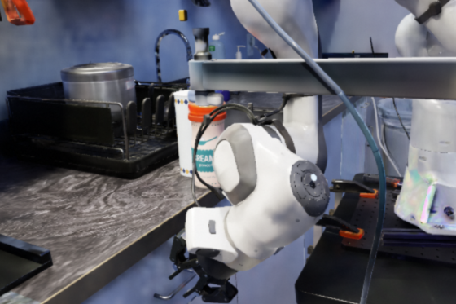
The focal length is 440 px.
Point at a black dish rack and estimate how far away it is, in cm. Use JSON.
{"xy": [67, 134], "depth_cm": 99.8}
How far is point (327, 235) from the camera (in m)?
0.87
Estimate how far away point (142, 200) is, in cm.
83.4
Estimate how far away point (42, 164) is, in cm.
107.2
